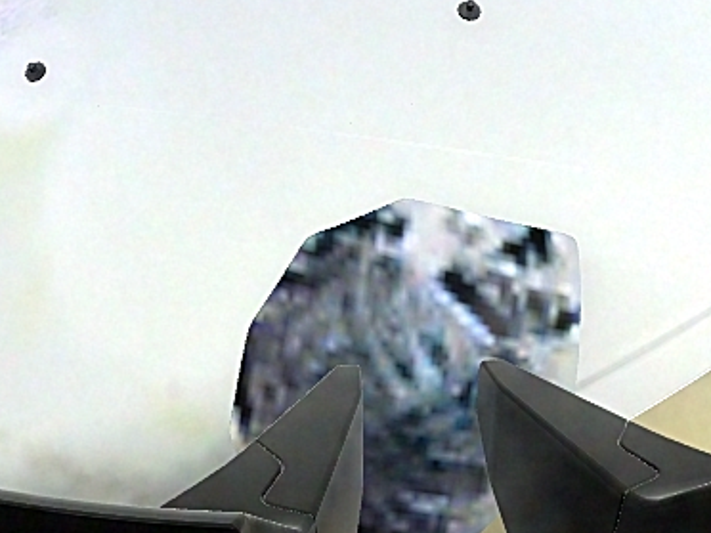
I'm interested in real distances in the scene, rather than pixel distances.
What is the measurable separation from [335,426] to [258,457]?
0.01 m

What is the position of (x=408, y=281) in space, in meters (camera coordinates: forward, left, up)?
(0.141, -0.012, -0.003)

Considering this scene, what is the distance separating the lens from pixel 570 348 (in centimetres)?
13.8

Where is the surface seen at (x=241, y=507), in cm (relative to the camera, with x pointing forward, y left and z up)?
(5.7, 1.1, -2.3)

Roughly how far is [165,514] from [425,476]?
10.5 centimetres

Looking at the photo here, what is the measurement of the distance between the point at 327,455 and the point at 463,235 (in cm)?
8.5

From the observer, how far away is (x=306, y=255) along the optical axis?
0.478 feet

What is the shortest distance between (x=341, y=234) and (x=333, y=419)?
0.07 meters

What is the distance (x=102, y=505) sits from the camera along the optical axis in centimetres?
3.4

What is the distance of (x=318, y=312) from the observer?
0.14 meters

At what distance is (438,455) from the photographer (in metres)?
0.13

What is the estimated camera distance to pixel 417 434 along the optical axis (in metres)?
0.13

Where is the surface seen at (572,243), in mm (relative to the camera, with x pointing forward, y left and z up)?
(144, -51, 5)

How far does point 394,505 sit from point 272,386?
3.7cm

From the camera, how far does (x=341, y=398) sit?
88 mm

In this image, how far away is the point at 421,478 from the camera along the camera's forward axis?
13.1cm

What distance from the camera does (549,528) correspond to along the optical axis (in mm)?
74
